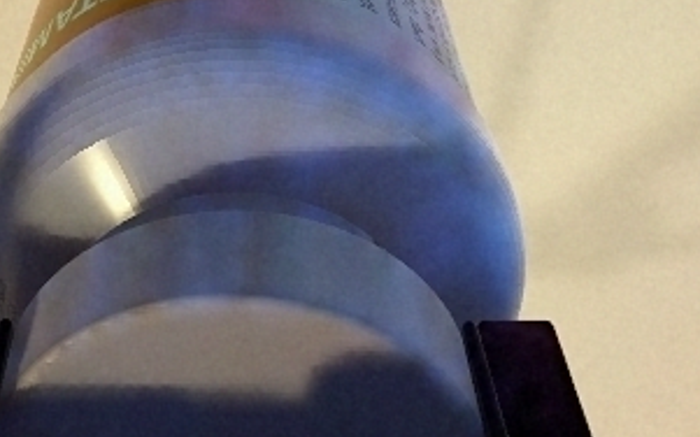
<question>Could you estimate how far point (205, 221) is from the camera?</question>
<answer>around 9.0 centimeters</answer>
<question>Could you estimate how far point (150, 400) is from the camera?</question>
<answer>around 8.8 centimeters</answer>
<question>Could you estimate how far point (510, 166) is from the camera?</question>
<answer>around 36.6 centimeters</answer>
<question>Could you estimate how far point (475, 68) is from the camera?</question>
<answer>around 34.5 centimeters</answer>
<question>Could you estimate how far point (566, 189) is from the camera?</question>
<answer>around 37.3 centimeters</answer>
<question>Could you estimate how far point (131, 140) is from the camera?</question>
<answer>around 9.8 centimeters</answer>
